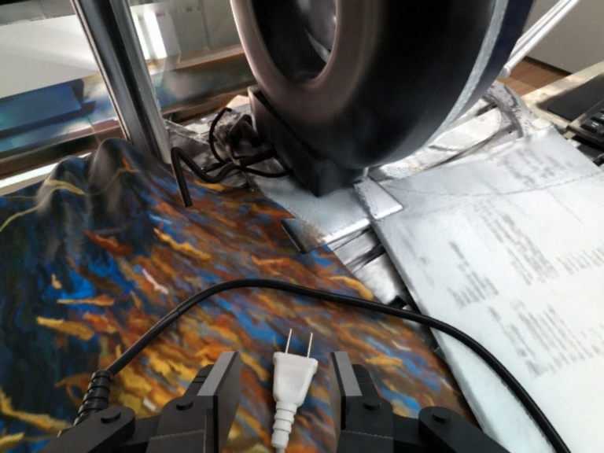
Not the pixel distance, the real one: how far is the white power cord plug at (285, 391) from the black power cord at (545, 425)?
13.1 centimeters
the depth at the black power cord at (545, 425)?
17.9 centimeters
Could you estimate how far point (231, 381) is from the camera?
13.2 centimeters
Does the white power cord plug at (285, 391) fall at a range of less than 8 centimeters from the camera? Reply YES or NO.
NO
What's the depth to point (34, 241)?
26.9 centimeters
